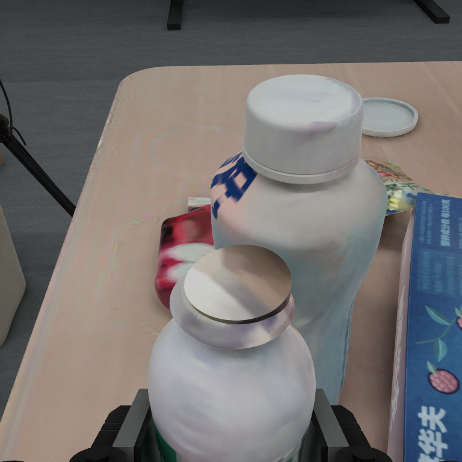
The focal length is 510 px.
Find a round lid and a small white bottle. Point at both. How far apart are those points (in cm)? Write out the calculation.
Round lid: at (383, 113), depth ≈ 51.3 cm
Small white bottle: at (225, 401), depth ≈ 10.8 cm
Difference in the image plane ≈ 21.6 cm
Depth difference = 51.3 - 10.8 = 40.5 cm
Straight-line distance = √(difference in the image plane² + depth difference²) = √(21.6² + 40.5²) = 45.9 cm
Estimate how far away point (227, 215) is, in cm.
18.4
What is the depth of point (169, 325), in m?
0.12
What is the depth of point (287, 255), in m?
0.18
